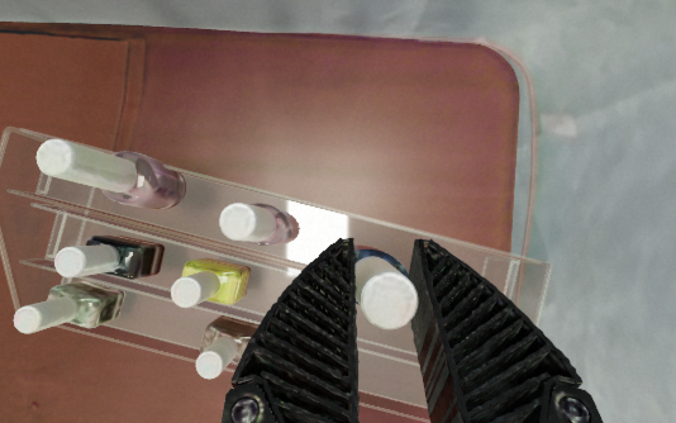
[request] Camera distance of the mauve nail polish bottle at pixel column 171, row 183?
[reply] 20.6 centimetres
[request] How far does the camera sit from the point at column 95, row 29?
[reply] 29.3 centimetres
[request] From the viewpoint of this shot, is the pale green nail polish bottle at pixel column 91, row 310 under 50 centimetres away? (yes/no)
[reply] yes
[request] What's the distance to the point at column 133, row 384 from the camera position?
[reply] 27.5 centimetres
